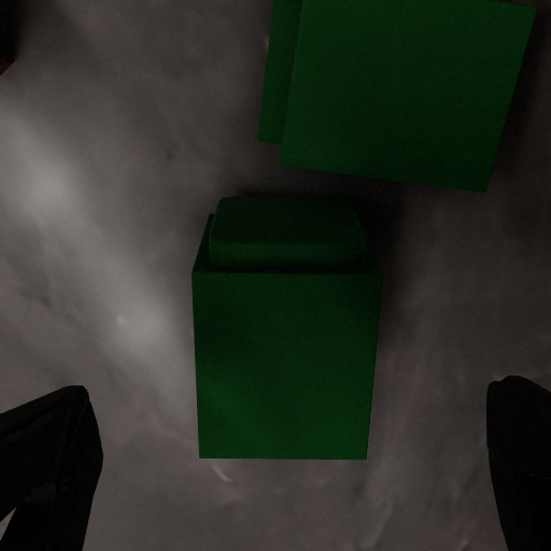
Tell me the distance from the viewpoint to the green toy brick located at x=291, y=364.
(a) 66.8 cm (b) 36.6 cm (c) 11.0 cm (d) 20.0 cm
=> (c)
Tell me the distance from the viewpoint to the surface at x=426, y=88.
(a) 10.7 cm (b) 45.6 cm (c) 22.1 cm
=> (a)
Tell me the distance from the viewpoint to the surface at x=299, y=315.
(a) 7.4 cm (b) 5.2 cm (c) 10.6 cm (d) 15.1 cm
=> (c)
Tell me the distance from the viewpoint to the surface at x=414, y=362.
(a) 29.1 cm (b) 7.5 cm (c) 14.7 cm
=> (c)
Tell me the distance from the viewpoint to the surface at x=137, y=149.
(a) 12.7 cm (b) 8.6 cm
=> (a)
